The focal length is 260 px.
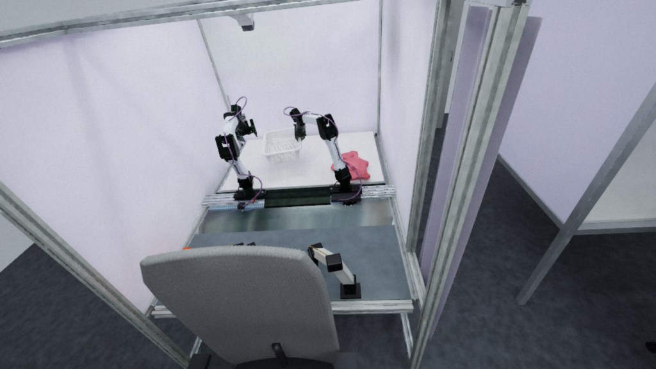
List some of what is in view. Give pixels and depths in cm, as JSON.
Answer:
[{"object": "white plastic basket", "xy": [268, 152], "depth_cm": 187.0}]

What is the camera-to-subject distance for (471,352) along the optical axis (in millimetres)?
1567

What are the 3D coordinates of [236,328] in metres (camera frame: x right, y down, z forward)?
(-0.342, 0.542, 0.991)

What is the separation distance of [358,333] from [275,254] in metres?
1.348

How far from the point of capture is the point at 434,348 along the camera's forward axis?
5.262 ft

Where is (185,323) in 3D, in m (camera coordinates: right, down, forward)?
(-0.487, 0.477, 0.903)

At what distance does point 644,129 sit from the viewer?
975mm

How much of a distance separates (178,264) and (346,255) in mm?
799

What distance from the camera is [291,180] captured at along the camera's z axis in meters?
1.814

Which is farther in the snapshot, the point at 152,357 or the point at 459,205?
the point at 152,357

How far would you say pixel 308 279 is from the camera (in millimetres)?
711

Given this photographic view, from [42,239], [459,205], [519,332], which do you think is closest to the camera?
[459,205]

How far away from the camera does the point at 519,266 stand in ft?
6.462

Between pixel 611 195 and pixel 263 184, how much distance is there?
6.643 feet

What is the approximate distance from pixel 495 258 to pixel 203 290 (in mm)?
2101

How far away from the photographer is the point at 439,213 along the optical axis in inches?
38.44

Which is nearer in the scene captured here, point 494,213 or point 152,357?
point 152,357

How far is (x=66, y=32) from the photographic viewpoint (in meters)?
0.918
